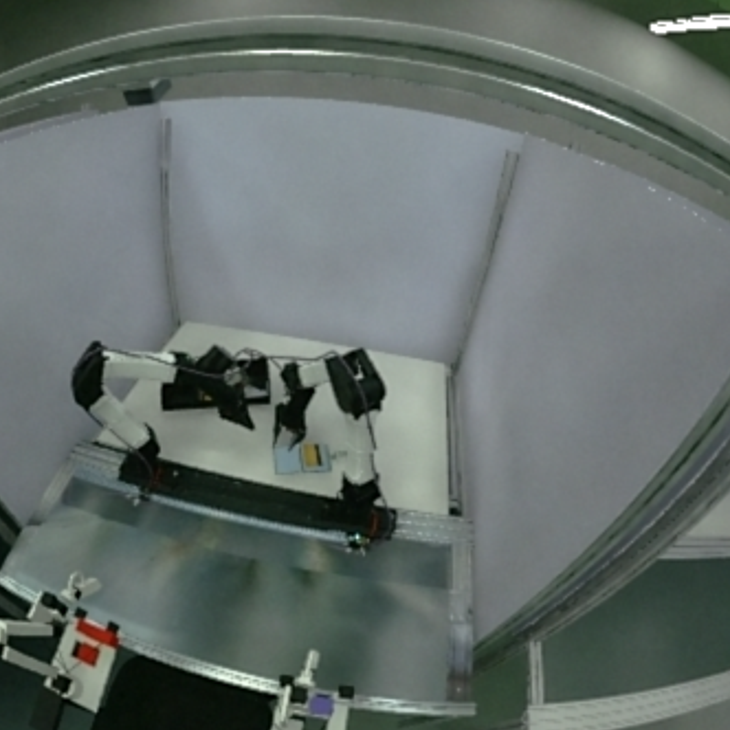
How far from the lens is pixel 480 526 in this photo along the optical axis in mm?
1007

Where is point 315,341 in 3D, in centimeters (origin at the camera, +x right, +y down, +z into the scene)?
(-19.8, -9.3, 165.2)

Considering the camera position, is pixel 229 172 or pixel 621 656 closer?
pixel 621 656

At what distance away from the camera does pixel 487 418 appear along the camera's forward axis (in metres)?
1.155

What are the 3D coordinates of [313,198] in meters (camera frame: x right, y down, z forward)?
(-0.177, -0.571, 1.340)

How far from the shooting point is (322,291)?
1.554 meters

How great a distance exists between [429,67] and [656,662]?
133.3 cm

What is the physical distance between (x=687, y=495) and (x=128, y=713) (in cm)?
137.3

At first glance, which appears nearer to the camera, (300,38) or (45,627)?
(300,38)

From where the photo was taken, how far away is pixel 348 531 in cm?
99.3

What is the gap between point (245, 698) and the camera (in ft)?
2.699

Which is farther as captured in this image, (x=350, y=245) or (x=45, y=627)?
(x=350, y=245)

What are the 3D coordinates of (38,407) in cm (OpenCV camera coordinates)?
(-91.5, 9.9, 90.5)

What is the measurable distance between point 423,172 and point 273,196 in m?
0.515

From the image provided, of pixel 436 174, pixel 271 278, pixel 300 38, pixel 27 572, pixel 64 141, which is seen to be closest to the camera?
pixel 300 38

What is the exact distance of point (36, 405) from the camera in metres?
0.896

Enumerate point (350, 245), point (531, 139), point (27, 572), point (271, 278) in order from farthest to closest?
point (271, 278), point (350, 245), point (531, 139), point (27, 572)

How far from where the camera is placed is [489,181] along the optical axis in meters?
1.225

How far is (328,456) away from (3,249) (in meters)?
1.061

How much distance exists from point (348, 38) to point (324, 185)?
1.176 m

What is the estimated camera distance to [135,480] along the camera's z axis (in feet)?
3.318

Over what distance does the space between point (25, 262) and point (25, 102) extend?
795 mm

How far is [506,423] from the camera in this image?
97.9 centimetres
